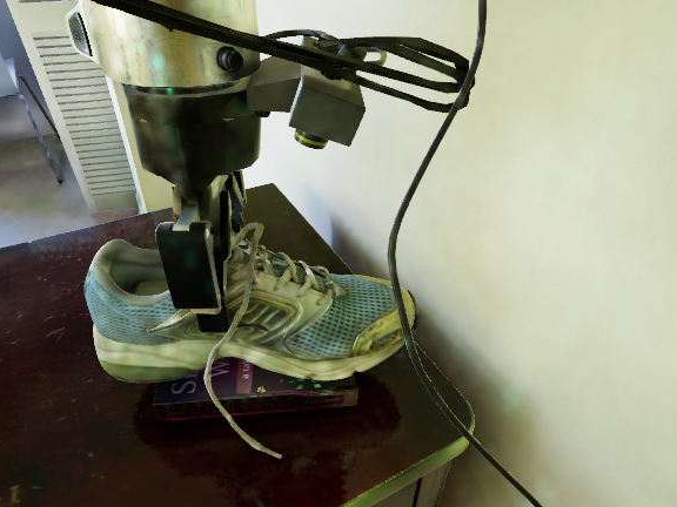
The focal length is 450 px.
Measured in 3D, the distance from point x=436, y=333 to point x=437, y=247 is 11.3 cm.
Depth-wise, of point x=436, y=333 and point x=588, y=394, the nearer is point x=588, y=394.
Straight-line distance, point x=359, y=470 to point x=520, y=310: 19.3 cm.
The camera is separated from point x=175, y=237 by 24.5 cm.
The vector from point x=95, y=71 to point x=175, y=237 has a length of 189.5 cm.
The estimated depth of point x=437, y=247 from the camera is 47.8 cm.
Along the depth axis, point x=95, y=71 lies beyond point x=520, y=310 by 136.9 cm.
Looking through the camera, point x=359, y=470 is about 34.5 cm away.
